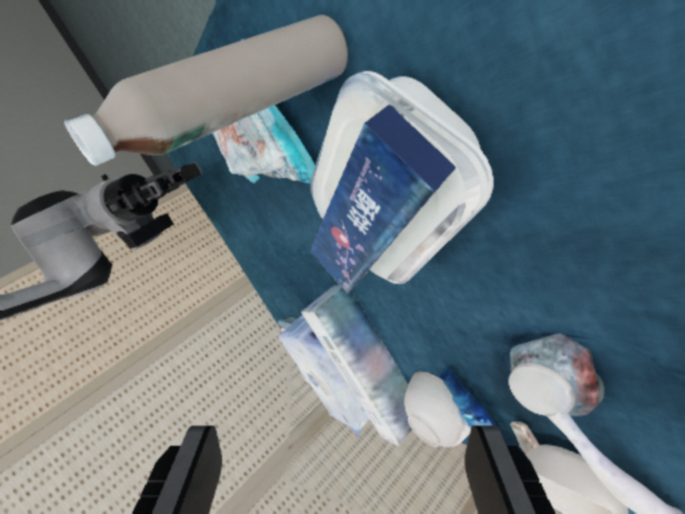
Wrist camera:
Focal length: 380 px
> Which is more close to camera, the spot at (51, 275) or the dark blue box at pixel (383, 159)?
The dark blue box at pixel (383, 159).
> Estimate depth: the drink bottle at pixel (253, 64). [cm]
28.5 centimeters.
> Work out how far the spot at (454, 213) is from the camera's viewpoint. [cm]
24.9 centimeters.
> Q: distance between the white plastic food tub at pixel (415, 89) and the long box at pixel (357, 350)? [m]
0.408 meters.
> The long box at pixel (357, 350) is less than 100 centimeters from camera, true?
Yes.
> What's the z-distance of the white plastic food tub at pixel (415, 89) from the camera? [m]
0.288 meters.
